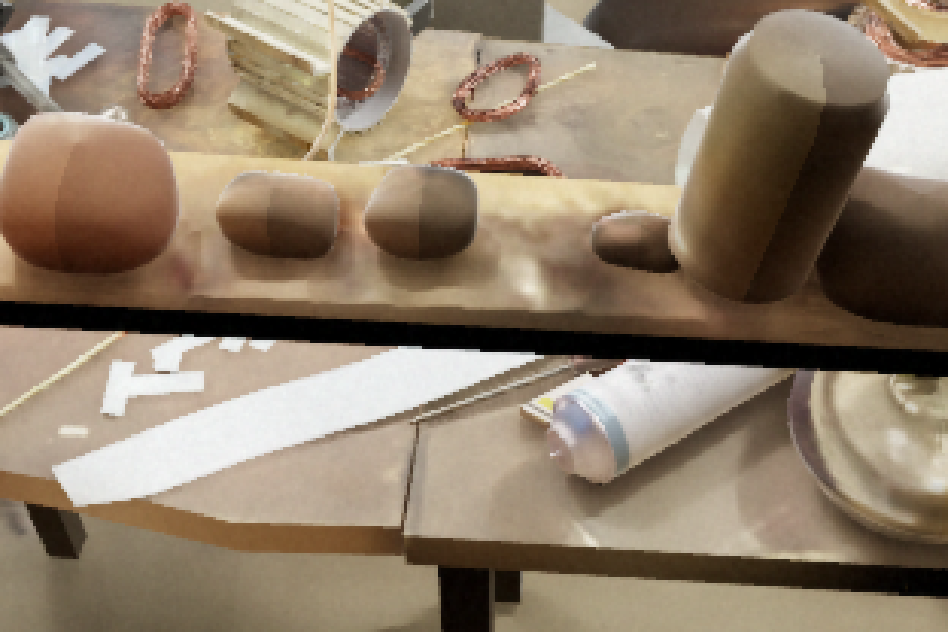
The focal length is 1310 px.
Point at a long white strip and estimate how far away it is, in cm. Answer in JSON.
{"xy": [350, 393], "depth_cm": 94.3}
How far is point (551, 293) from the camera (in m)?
0.705
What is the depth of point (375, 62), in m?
1.138
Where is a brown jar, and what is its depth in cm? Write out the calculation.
Position in the image: (752, 153)
Edges: (711, 291), (838, 21)
Span in the image = √((838 − 711)² + (291 − 21)²) = 298 px
Actual span ≈ 15.1 cm
Depth = focal length × actual span / span in the image = 1310 × 15.1 / 298 = 66.4 cm
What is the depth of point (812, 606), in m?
1.807
